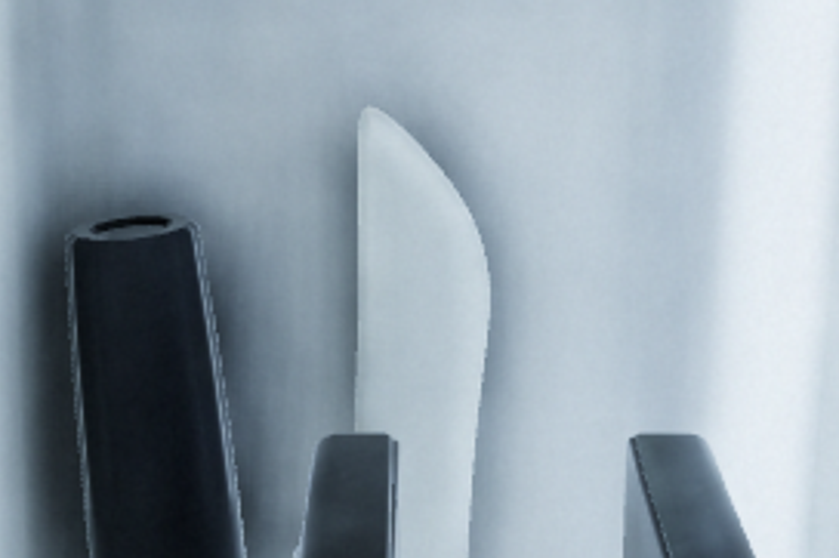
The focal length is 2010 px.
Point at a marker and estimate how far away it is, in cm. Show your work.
Position in the image: (140, 408)
Edge pixels: (80, 445), (228, 428)
Span in the image = √((228 - 80)² + (445 - 428)²) = 149 px
Physical span ≈ 1.8 cm
Distance from the camera = focal length × physical span / span in the image = 2010 × 1.8 / 149 = 24.3 cm
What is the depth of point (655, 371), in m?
0.250
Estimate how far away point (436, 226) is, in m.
0.238
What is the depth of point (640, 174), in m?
0.244
